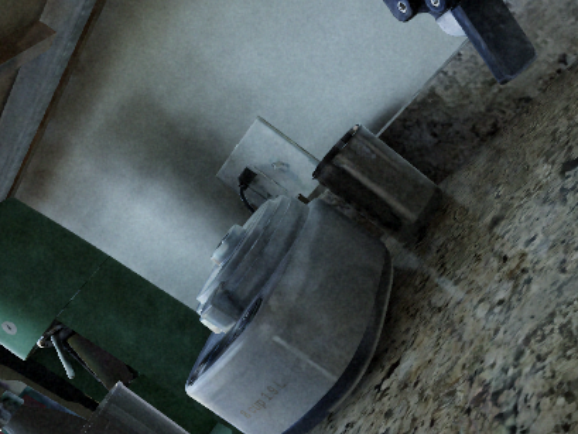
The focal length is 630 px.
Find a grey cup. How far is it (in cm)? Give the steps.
Position in the image: (370, 188)
Opposite edges: (358, 211), (402, 158)
Apparent size = sqrt((402 - 358)^2 + (211 - 158)^2) = 69 px
True size ≈ 8.3 cm
Depth = focal length * true size / apparent size = 630 * 8.3 / 69 = 75.8 cm
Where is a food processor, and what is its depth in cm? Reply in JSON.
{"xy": [311, 310], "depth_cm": 59.1}
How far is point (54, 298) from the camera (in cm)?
76.3
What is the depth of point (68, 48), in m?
0.776
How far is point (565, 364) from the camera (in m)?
0.379
